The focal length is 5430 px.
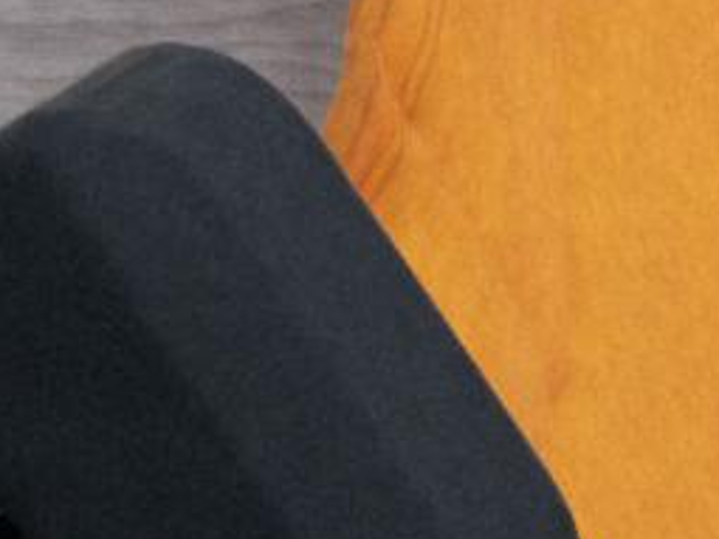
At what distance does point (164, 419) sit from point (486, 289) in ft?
0.572

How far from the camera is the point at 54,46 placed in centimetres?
79.1

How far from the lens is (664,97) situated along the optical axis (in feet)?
2.224

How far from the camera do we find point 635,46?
26.57 inches

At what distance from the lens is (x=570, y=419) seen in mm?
628

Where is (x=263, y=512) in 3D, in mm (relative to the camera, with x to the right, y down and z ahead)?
(-8, 19, 427)

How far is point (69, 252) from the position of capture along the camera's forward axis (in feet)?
1.402

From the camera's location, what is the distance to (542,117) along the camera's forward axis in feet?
2.088

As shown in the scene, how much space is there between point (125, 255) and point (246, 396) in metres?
0.015

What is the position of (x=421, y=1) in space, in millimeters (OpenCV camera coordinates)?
(7, -29, 591)

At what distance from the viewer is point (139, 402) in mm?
430

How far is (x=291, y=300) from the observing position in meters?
0.423

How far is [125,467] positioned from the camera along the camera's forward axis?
0.433 metres

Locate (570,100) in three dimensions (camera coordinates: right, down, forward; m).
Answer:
(0.026, -0.020, 0.654)
